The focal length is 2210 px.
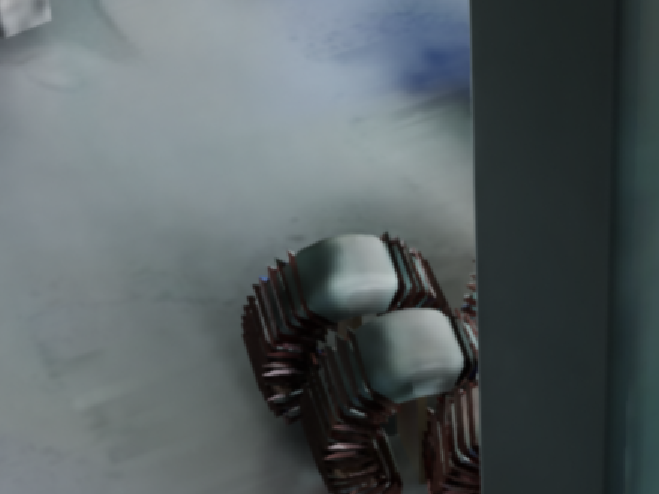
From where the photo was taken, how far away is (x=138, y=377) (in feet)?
1.35

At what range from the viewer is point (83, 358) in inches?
16.41

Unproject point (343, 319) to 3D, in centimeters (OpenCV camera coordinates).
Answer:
(0.2, 1.2, 37.8)

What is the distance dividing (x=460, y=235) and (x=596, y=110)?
0.21 m

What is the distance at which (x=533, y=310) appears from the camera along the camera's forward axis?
26.4 cm

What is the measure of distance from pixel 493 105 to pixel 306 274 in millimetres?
127

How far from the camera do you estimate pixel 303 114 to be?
1.547 ft

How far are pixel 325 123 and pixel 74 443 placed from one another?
0.10 meters

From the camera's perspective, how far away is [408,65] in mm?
483

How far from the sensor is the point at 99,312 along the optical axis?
42.6 centimetres

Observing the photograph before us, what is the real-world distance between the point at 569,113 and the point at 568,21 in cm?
1.2

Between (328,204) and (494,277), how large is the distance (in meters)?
0.18

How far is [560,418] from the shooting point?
266mm

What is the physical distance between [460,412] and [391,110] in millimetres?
128

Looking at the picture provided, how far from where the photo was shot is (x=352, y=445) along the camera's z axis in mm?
365

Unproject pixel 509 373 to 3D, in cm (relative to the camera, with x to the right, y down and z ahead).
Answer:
(2.3, 1.6, 27.9)

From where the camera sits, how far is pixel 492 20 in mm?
247

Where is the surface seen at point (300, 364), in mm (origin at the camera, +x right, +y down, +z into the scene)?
(-5, 20, 381)
